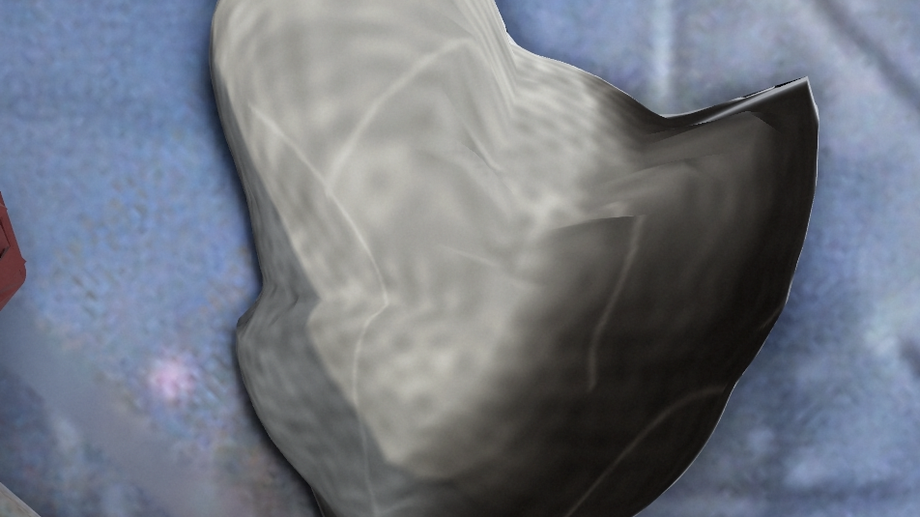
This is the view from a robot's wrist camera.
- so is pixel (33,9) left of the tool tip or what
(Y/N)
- Y
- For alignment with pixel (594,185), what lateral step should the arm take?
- Right 0.4 in
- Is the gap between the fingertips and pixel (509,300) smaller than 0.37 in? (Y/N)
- N
